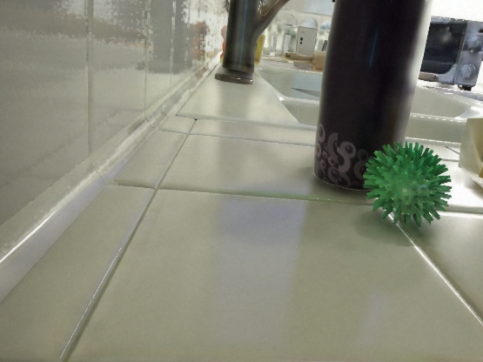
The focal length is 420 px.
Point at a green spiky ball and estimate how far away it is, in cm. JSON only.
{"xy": [417, 191], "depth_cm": 17.4}
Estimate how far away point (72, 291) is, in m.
0.112
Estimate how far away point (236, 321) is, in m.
0.110
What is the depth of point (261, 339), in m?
0.105
